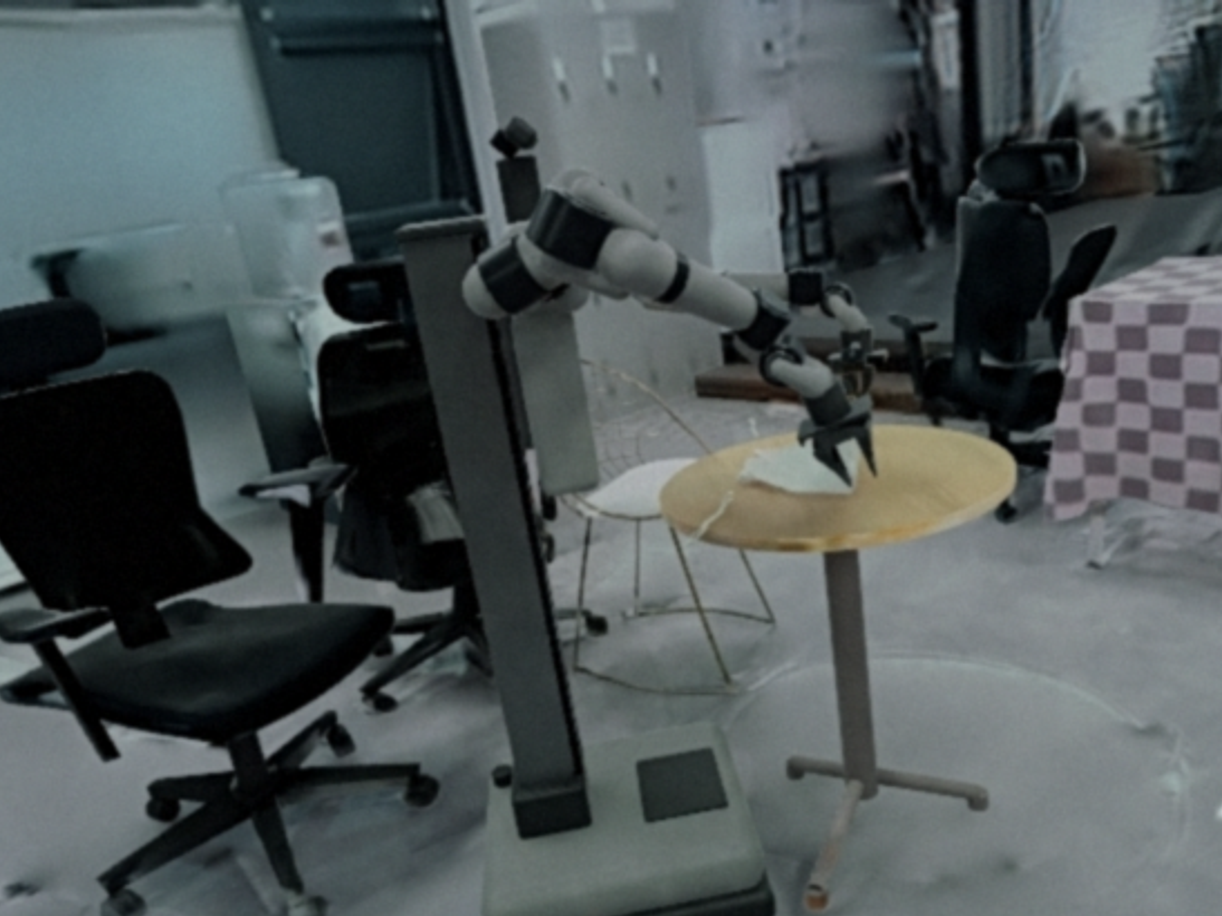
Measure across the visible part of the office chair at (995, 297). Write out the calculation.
Real size: about 87.7 cm
Opposite edges: (960, 415), (1042, 141)
Size in pixels = sqrt((1042 - 960)^2 + (415 - 141)^2) = 286 px
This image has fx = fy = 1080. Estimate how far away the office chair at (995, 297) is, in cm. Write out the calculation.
Distance = focal length * real size / size in pixels = 1080 * 87.7 / 286 = 331.2 cm
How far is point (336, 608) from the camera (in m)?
2.304
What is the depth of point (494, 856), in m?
1.856
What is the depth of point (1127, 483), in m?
2.987
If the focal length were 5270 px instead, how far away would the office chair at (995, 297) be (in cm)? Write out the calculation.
Distance = focal length * real size / size in pixels = 5270 * 87.7 / 286 = 1616.0 cm
